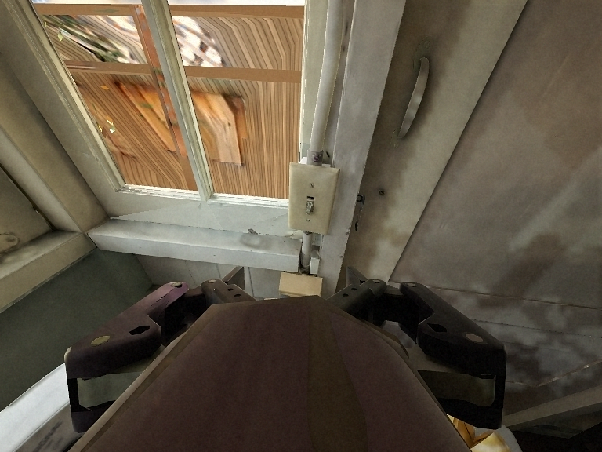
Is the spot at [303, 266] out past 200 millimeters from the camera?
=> yes
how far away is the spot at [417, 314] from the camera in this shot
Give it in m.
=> I'd say 0.106 meters.
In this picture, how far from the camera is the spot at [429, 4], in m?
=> 0.206 meters from the camera.
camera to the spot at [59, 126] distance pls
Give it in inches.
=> The camera is 12.4 inches from the spot at [59, 126].
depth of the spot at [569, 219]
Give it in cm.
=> That's 31.7 centimeters.
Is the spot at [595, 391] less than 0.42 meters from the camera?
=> no
